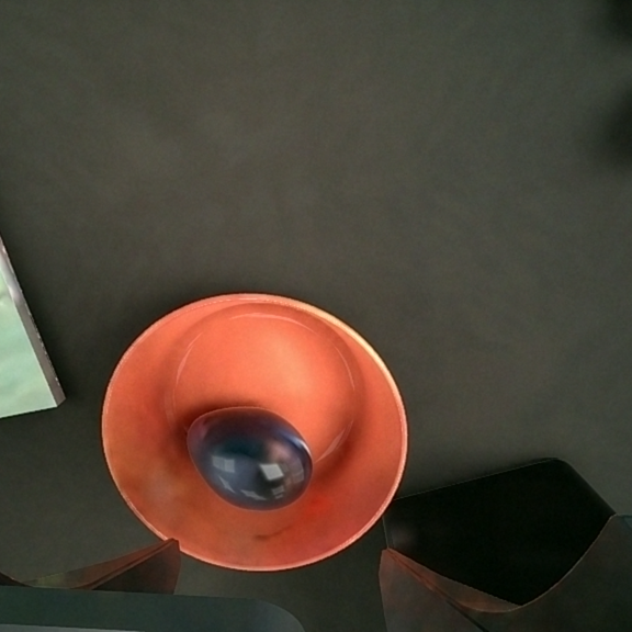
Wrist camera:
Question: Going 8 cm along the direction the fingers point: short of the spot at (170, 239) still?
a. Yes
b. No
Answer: a

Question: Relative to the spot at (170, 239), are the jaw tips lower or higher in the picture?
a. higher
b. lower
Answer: b

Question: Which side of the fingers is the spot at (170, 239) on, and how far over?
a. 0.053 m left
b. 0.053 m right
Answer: a

